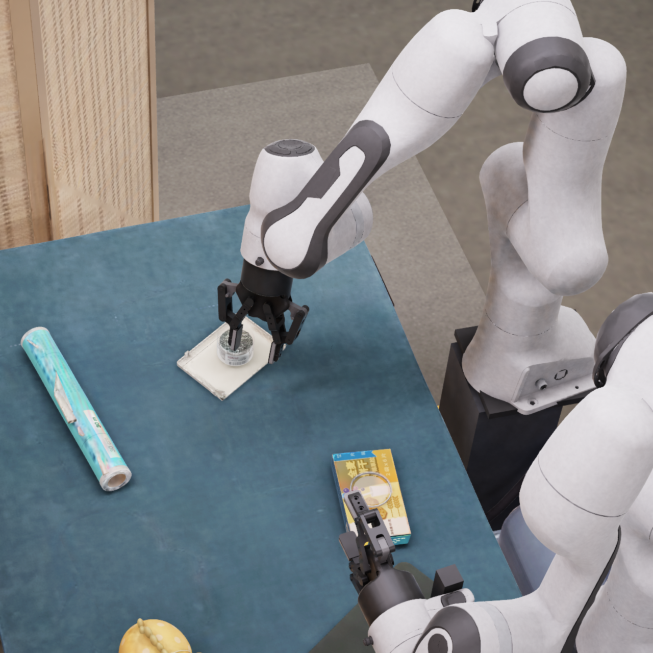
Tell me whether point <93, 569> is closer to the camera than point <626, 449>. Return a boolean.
false
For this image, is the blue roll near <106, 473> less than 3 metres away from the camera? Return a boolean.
true
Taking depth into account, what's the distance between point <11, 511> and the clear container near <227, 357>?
0.40 metres
